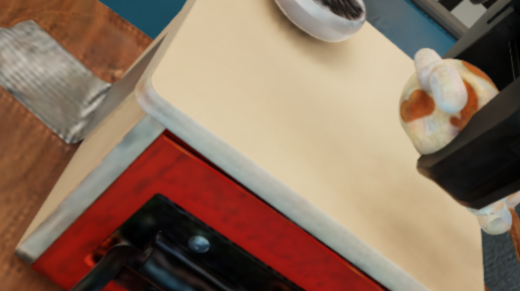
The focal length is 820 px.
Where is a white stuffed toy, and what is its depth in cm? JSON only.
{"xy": [443, 104], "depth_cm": 25.1}
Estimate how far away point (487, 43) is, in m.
0.285
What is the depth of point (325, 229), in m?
0.276
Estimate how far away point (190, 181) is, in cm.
27.8
